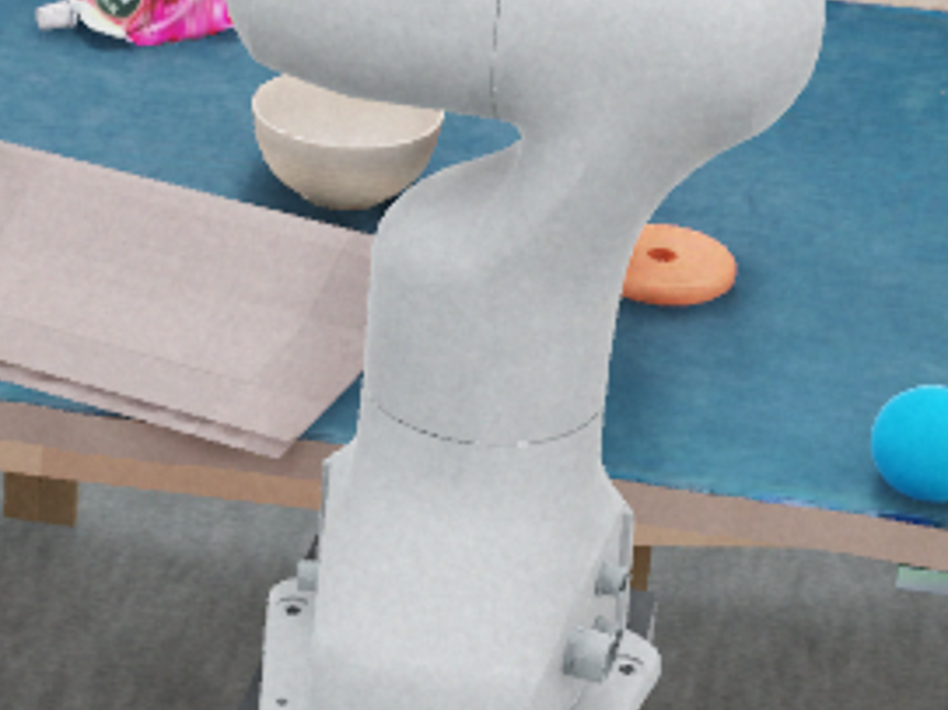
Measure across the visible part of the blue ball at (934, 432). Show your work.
True span ≈ 6.0 cm
Edges: (934, 384), (934, 500)
Span in the image = 500 - 384 = 116 px
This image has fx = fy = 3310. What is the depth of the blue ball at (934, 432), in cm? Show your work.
Distance from the camera = focal length * true span / span in the image = 3310 * 6.0 / 116 = 171.2 cm
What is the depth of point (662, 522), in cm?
175.2
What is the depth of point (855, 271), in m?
1.97
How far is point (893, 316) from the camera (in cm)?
191.6
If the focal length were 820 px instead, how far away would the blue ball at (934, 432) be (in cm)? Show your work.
Distance from the camera = focal length * true span / span in the image = 820 * 6.0 / 116 = 42.4 cm
